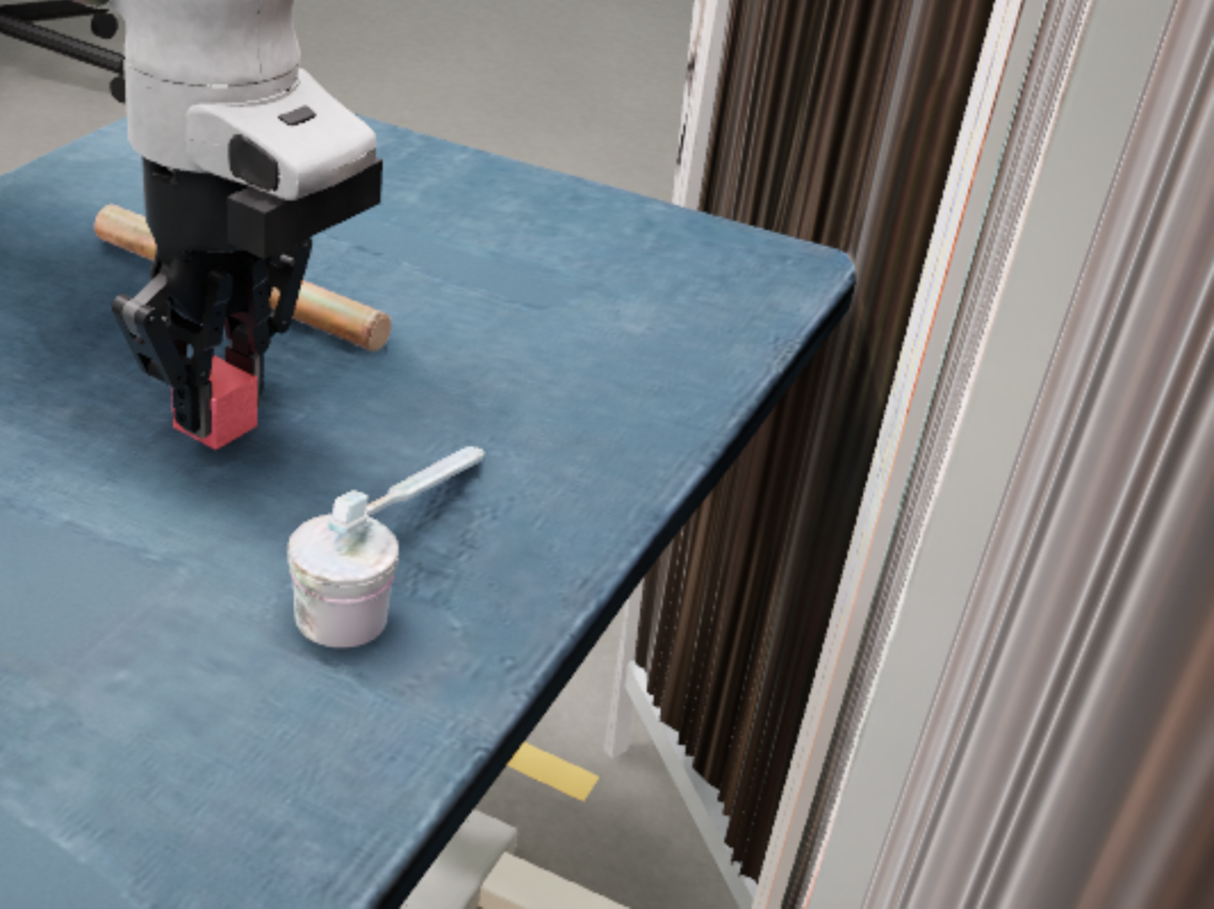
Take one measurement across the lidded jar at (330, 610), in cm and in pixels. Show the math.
True size ≈ 4.6 cm
Edge pixels: (294, 610), (386, 612)
Size in the image = √((386 - 294)² + (612 - 610)²) = 92 px
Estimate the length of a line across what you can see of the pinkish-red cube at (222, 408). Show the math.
True size ≈ 4.8 cm
Edge pixels: (203, 443), (243, 371)
Size in the image = √((243 - 203)² + (443 - 371)²) = 82 px
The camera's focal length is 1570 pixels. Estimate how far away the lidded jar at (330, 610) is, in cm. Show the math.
Depth = focal length · true size / size in the image = 1570 · 4.6 / 92 = 78.5 cm
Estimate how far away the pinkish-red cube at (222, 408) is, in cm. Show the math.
Depth = focal length · true size / size in the image = 1570 · 4.8 / 82 = 91.9 cm
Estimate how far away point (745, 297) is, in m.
1.117
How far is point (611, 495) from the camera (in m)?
0.902
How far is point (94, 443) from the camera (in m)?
0.904
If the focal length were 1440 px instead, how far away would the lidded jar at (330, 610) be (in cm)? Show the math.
Depth = focal length · true size / size in the image = 1440 · 4.6 / 92 = 72.0 cm
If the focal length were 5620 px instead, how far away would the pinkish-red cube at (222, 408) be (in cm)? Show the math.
Depth = focal length · true size / size in the image = 5620 · 4.8 / 82 = 329.0 cm
